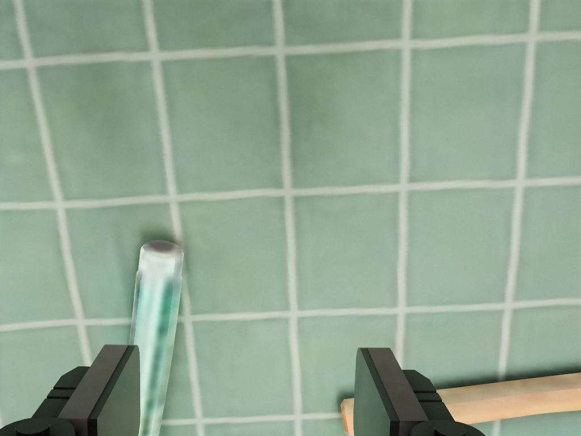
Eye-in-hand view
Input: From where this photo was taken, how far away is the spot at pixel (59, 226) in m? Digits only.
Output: 0.240
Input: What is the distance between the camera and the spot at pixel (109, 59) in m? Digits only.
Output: 0.217
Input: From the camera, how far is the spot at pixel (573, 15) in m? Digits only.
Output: 0.213
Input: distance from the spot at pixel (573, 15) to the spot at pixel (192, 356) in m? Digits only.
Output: 0.174
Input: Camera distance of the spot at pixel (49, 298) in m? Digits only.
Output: 0.251
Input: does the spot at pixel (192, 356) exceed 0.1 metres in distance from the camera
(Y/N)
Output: Y
